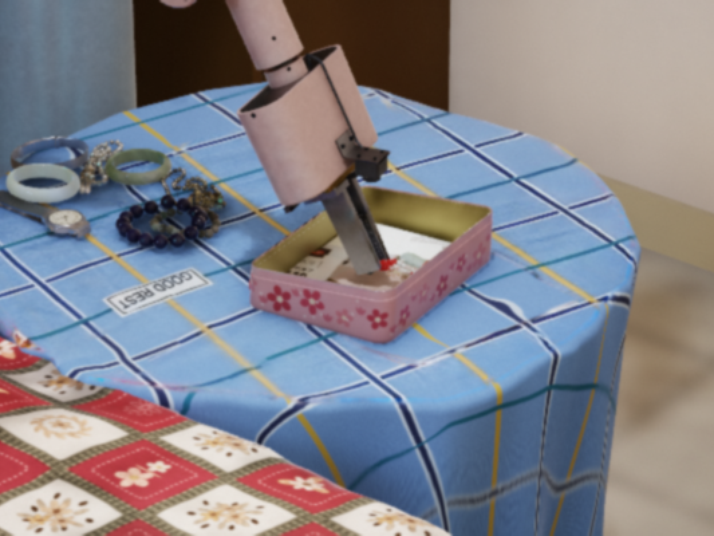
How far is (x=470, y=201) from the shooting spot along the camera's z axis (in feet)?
10.225

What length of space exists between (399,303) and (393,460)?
0.146 meters

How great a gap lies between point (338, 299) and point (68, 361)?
247 mm

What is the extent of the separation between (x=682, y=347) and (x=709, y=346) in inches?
1.37

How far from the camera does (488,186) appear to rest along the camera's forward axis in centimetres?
314.5

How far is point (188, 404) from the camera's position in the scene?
2792 millimetres

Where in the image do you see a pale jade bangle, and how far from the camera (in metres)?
[71, 186], 3.115 metres

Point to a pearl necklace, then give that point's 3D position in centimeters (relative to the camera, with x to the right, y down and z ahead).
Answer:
[103,153], at (-25.4, -11.5, 320.1)

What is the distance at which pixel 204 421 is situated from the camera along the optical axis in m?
2.799

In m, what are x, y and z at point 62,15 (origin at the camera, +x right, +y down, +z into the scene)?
(-0.308, -0.264, 3.332)

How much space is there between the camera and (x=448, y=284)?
293.3cm

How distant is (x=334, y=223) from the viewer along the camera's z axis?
2.927 m

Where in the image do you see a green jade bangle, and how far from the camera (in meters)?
(135, 156), 3.193 meters

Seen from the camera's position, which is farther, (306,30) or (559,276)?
(306,30)

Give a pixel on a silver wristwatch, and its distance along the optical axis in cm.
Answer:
(51,220), 305.4 cm

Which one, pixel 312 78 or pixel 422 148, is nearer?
pixel 312 78

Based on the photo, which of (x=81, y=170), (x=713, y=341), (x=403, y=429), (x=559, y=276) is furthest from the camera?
(x=713, y=341)

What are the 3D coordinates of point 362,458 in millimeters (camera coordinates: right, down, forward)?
(5, 168, 2812)

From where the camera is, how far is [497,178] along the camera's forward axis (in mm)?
3161

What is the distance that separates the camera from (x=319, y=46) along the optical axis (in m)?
4.191

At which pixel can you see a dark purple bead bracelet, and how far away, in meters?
(122, 223), 3.049 meters

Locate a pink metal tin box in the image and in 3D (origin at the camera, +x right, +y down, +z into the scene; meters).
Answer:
[373,326], at (0.014, 0.052, 2.854)

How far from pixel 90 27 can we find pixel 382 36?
0.996 metres
